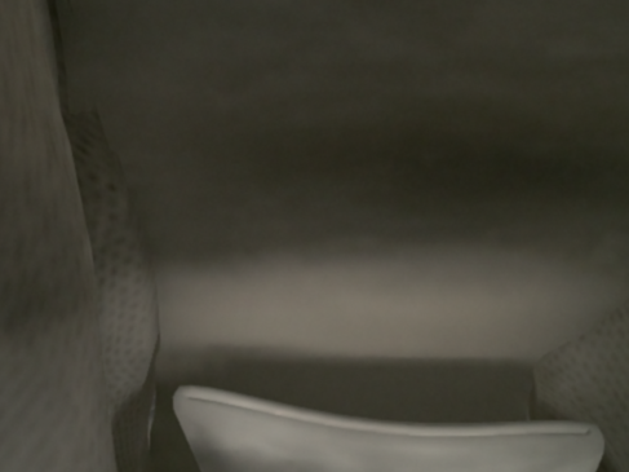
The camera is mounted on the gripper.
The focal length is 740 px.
Verify: pixel (141,398) has smaller depth from the camera than pixel (332,221). Yes or no?
No
how far behind pixel (584,101), depth-wise, is pixel (168,217)? I need it in centimetres. Digits only.
2.7
Check: pixel (570,58) nearer than 5 centimeters to camera? Yes or no?
No
Give the depth of pixel (570,32) relative to the camera. I need it in centimetres. Digits only.
6.4
Based on this photo, what's the distance between pixel (570,32) and pixel (332,221)? I need it in centimetres. Digits only.
3.6
Distance of pixel (584,101) relative to pixel (168,217)? I need it in centimetres. Digits only.
5.2
Judging from the image, how far is pixel (350,461) from pixel (570,58)? I need it in centimetres. Digits only.
4.4
Is the gap between the camera and pixel (350,461) smaller than 20 centimeters? Yes or no?
Yes
